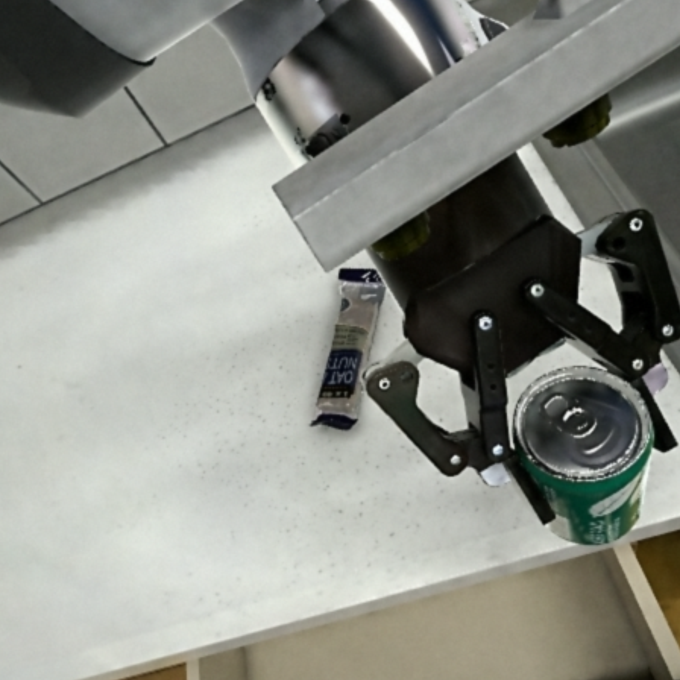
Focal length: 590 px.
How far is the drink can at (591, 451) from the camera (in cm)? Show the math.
Physical size ≈ 5.2 cm
Edges: (531, 476), (652, 428)
Size in the image = sqrt((652 - 531)^2 + (476 - 428)^2) = 130 px
Depth = focal length * physical size / size in the image = 590 * 5.2 / 130 = 23.6 cm
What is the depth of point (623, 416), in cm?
25.0
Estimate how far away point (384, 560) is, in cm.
42.7
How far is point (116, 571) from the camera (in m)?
0.50
